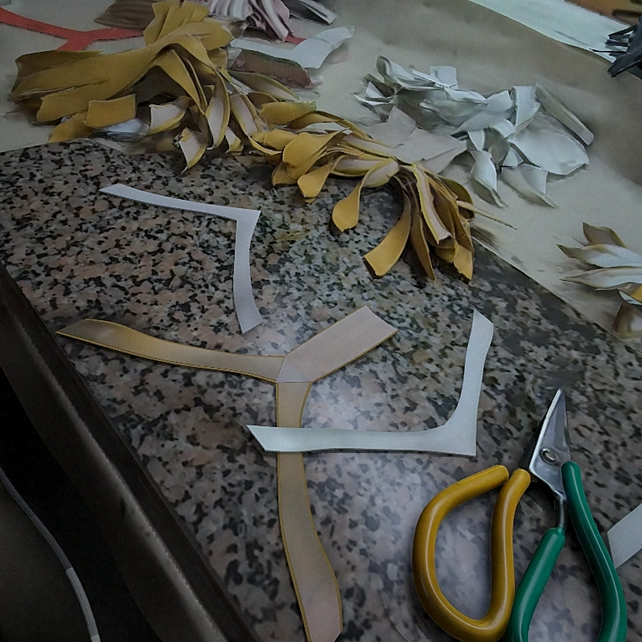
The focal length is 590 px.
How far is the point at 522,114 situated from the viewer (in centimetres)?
66.0

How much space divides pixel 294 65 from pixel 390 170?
9.68 inches

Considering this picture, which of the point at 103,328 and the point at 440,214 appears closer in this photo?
the point at 103,328

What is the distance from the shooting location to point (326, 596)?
276mm

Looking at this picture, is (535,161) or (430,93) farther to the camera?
(430,93)

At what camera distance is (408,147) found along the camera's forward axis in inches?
23.89

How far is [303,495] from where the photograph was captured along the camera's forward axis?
0.312 m

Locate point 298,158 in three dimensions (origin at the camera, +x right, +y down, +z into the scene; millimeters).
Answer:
(-21, -146, 530)

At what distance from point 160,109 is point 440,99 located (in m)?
0.345

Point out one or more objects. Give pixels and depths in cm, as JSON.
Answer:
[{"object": "white angled strip", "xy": [436, 440], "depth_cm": 35.2}, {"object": "scissors", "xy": [548, 456], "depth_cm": 34.5}]

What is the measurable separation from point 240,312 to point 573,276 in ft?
0.959

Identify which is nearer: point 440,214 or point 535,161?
point 440,214

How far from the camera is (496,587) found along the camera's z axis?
0.935ft

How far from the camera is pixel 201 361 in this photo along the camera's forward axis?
0.368 metres

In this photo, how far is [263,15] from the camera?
0.838m

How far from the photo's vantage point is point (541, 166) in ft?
2.083

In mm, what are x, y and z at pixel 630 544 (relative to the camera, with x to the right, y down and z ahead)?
(169, 122, 321)

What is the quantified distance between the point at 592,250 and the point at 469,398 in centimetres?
24.5
